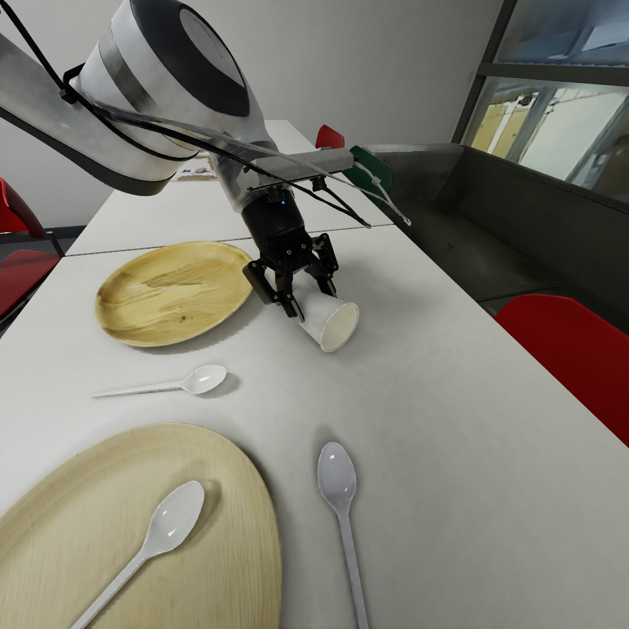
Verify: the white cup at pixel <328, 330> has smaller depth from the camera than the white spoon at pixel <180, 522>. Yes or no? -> No
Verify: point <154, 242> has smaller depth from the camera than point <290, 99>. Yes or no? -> Yes
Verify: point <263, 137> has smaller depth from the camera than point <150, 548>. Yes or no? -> No
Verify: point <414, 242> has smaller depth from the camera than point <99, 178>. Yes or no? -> No
